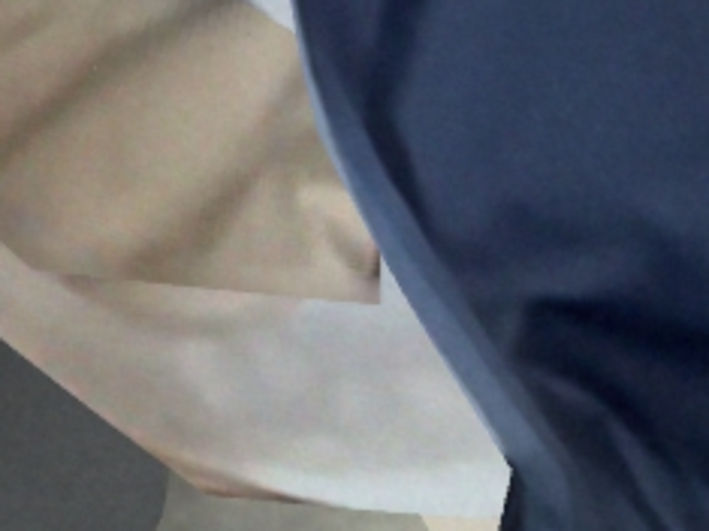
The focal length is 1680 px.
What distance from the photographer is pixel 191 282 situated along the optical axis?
43.8 cm

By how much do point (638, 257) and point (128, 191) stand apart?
250 millimetres

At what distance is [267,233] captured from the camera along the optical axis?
1.396ft

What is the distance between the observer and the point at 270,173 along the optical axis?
0.420m

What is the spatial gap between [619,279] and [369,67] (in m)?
0.058

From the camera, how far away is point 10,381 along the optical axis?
999 millimetres

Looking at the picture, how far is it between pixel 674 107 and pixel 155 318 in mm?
240

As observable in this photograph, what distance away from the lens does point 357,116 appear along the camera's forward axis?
0.257 m

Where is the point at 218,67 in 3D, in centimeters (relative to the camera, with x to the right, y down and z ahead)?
(-3.4, -4.9, 41.6)

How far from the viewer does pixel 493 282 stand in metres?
0.235

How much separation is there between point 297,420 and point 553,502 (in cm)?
15.4

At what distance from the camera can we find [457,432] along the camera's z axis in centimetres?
39.8

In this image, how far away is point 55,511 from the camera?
1.041 m

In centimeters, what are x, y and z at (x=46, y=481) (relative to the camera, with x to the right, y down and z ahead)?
(-18.6, 13.0, 103.1)

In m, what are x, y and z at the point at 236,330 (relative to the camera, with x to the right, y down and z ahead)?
(-0.028, 0.016, 0.408)

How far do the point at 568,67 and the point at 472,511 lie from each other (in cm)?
21.8

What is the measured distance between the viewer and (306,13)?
0.264m
